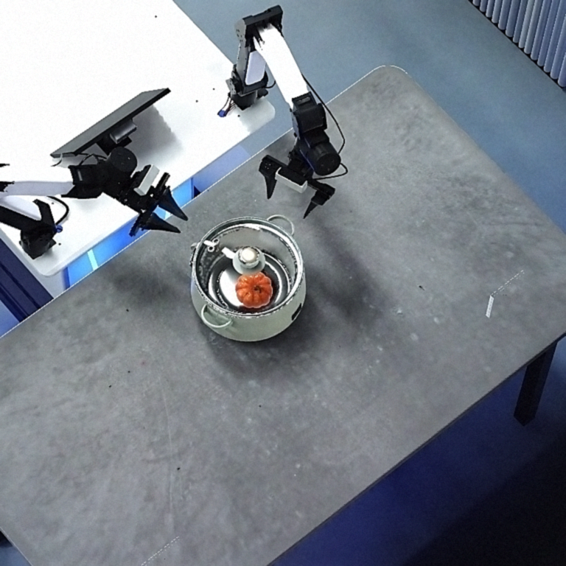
Measure the straight-line distance from the clear glass lid at [265, 265] to the green electric pot at [239, 326]. In m, please. Digits only.
Answer: 0.14
What distance separates the green electric pot at [239, 326] from the camera, in m? Digits only.
Answer: 4.51
Depth to the clear glass lid at [265, 265], please. In m, please. Digits only.
Answer: 4.50
Pixel [282, 324] vs pixel [472, 79], which is nearer the lens?
Answer: pixel [282, 324]
If I drew a straight line from pixel [282, 324] to pixel [347, 390], how long would it be, in m? Digits only.
Answer: 0.20
Distance of pixel [525, 141] from the lens, in m? Digits only.
Answer: 5.71
